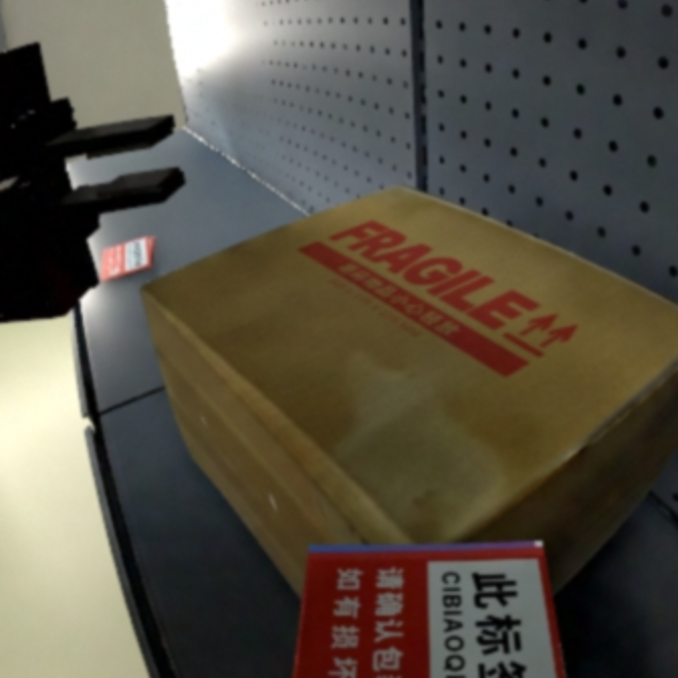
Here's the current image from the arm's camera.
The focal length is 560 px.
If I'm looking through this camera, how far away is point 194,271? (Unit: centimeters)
28.0 centimeters from the camera.
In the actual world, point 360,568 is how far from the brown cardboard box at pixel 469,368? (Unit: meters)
Close to 0.094 meters.
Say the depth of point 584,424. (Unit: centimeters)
Close to 16.0 centimeters.
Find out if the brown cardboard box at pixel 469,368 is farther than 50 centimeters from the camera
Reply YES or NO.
NO
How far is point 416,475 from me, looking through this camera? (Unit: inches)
Looks like 6.0 inches.
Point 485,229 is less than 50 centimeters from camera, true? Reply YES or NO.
YES
